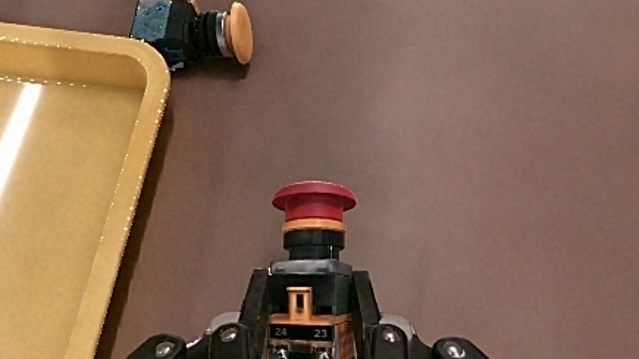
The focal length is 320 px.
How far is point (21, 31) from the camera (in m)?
0.220
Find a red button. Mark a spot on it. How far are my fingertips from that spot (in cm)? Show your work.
Where the fingertips would meet: pixel (313, 291), depth: about 14.9 cm
Red button: pixel (312, 296), depth: about 12.4 cm
Forward = object depth - fingertip depth = 12.4 - 14.9 = -2.5 cm
Right of the fingertips: about 0.0 cm
Down from the fingertips: about -0.3 cm
Distance = sqrt(forward^2 + right^2 + down^2) = sqrt((-2.5)^2 + 0.0^2 + (-0.3)^2) = 2.5 cm
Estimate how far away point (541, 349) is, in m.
0.202
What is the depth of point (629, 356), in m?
0.201
